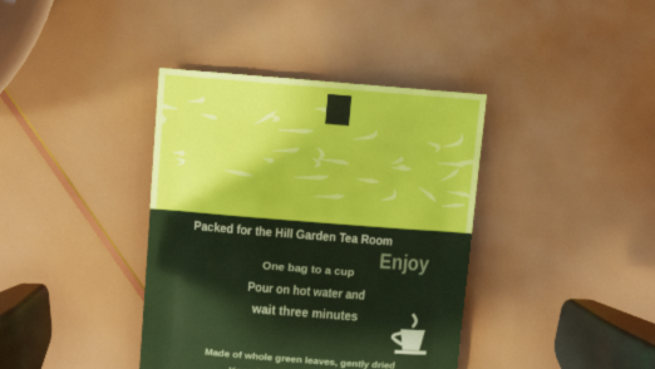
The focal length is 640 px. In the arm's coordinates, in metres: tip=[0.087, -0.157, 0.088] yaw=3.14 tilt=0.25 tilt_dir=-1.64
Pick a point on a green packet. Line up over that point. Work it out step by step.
Green packet: at (276, 237)
Spot straight below the gripper: (295, 297)
Gap right in the image ≈ -0.004 m
Gap up in the image ≈ 0.012 m
Image right, in the arm's axes = (cos(yaw), sin(yaw)) = (cos(3.14), sin(3.14)) = (-1.000, 0.002)
Image up, in the arm's axes = (-sin(yaw), cos(yaw)) = (-0.002, -1.000)
Move = gap right × image right + gap up × image up = -0.004 × (-1.000, 0.002) + 0.012 × (-0.002, -1.000) = (0.004, -0.012) m
Target = tip + move = (0.087, -0.157) + (0.004, -0.012) = (0.091, -0.169) m
Length of the move = √(0.004² + (-0.012)²) = 0.013 m
Lined up before the move (within 0.02 m)? 0.013 < 0.02, so yes
